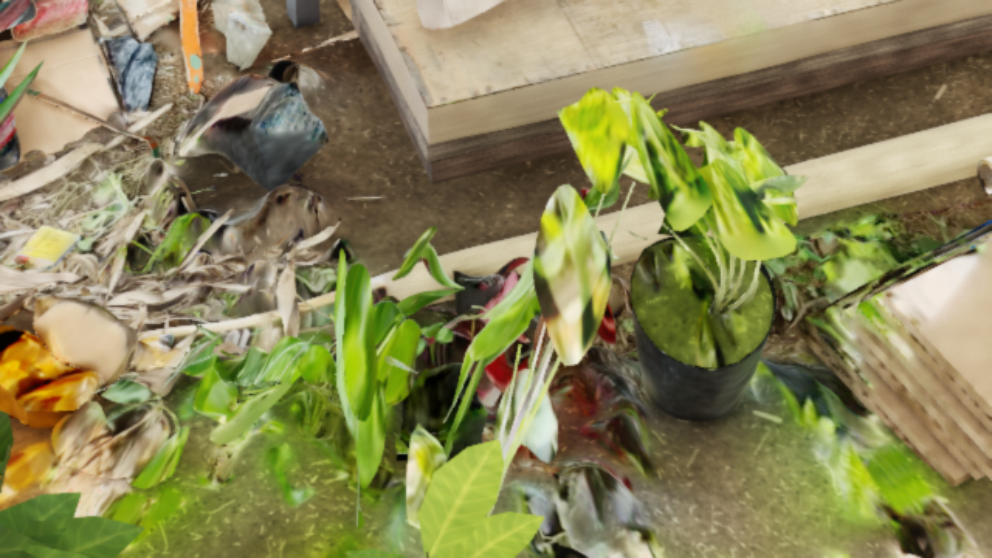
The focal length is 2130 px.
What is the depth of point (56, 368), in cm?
285.9
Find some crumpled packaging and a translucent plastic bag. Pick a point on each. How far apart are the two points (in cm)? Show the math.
Crumpled packaging: pixel (272, 149), depth ≈ 314.6 cm
Translucent plastic bag: pixel (254, 33), depth ≈ 340.1 cm
Difference across the image ≈ 20.8 cm
Depth difference = 340.1 − 314.6 = 25.5 cm
Straight-line distance = √(difference across the image² + depth difference²) = √(20.8² + 25.5²) = 32.9 cm
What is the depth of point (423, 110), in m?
3.014
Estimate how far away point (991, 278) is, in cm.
283.3
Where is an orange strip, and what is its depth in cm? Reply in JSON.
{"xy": [186, 39], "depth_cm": 349.0}
